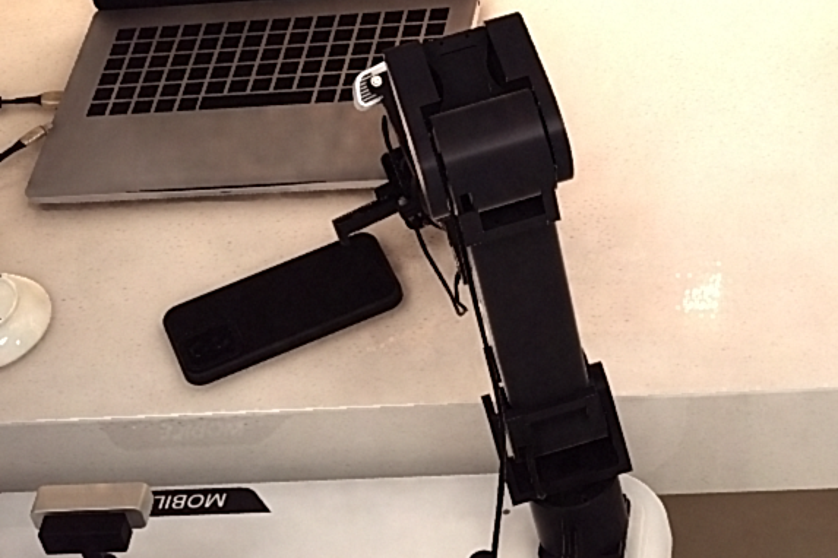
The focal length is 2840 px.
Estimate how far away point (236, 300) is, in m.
2.02
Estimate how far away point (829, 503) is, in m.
2.04
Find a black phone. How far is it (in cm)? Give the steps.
Pixel: (256, 329)
Endpoints: (174, 351), (390, 264)
Size in pixels = √((390 - 174)² + (351 - 264)²) = 233 px
Actual size ≈ 16.3 cm
Distance = focal length · actual size / size in pixels = 2840 · 16.3 / 233 = 198.7 cm
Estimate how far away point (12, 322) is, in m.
2.03
